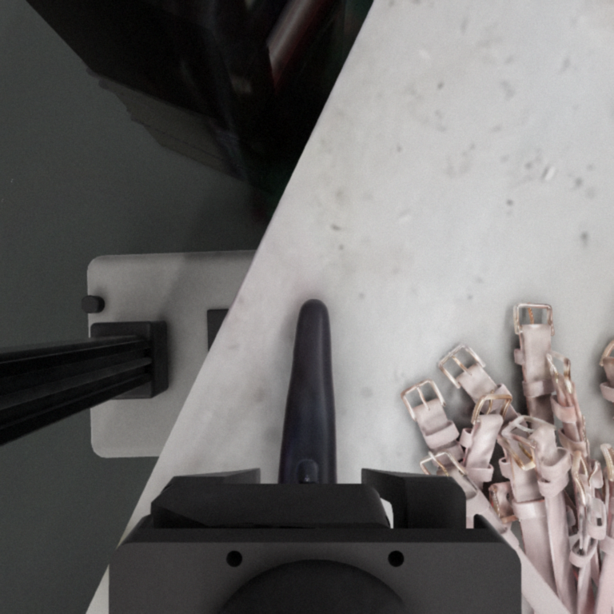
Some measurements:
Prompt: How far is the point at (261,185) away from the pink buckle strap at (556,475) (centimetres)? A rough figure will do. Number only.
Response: 91

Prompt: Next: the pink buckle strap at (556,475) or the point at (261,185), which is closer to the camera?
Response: pink buckle strap at (556,475)

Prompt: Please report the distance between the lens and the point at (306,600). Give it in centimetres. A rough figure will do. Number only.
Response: 8

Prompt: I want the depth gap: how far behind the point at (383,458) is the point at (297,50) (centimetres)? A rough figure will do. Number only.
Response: 46

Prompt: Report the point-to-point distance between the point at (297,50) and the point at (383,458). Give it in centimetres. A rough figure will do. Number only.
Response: 79

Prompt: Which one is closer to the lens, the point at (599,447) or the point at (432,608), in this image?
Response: point at (432,608)

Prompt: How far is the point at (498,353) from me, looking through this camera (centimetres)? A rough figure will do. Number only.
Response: 27

